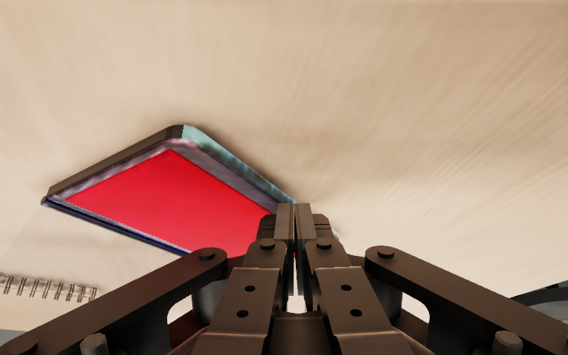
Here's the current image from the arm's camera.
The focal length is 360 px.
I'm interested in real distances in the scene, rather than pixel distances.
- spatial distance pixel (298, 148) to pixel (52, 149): 9.4 centimeters
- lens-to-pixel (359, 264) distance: 11.3 centimeters
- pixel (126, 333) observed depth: 8.4 centimeters
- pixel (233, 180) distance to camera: 14.3 centimeters
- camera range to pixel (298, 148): 13.7 centimeters
